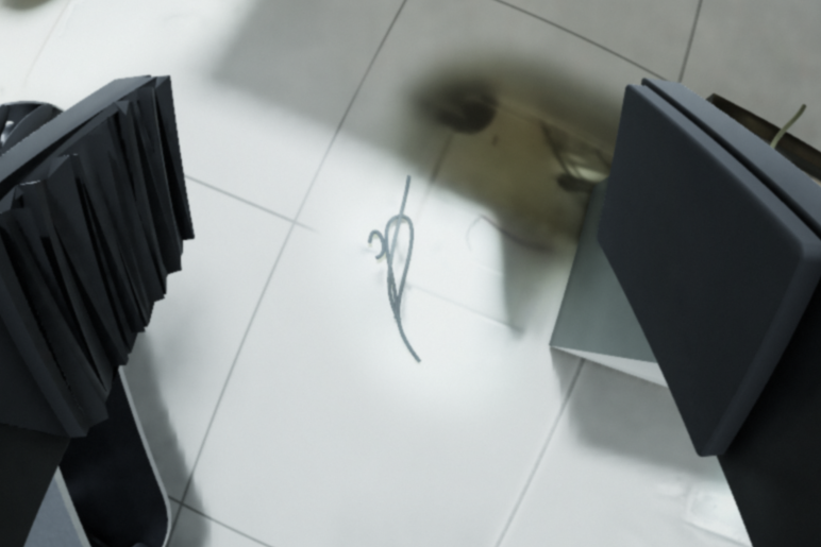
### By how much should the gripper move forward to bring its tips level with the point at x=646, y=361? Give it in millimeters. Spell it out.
two hundred four millimetres

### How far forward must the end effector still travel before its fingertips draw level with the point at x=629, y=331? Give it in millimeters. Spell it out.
two hundred fifty-four millimetres

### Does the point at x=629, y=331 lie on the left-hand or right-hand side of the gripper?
right

